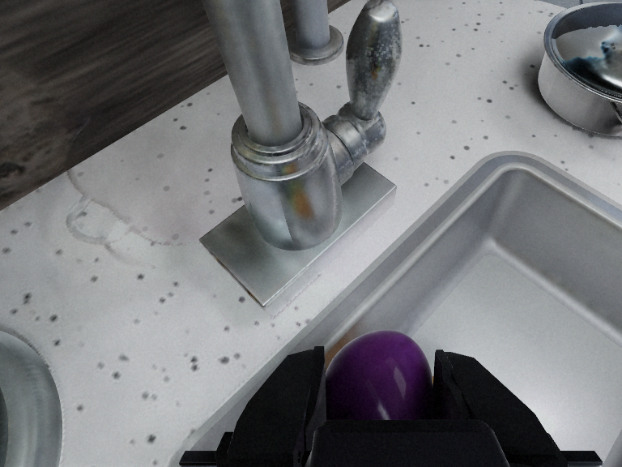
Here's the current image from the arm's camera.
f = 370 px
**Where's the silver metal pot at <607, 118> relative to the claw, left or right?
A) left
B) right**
B

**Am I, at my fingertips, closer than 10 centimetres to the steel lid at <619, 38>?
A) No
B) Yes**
A

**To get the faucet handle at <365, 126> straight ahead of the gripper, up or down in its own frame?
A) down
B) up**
B

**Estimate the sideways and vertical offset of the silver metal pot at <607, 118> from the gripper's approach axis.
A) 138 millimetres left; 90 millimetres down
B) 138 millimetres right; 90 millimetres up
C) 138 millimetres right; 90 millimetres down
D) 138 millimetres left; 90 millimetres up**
B

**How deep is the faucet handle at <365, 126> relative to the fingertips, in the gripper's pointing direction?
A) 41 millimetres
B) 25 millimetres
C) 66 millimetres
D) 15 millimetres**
C

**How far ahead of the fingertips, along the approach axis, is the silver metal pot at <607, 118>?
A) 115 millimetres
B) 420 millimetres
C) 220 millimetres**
A

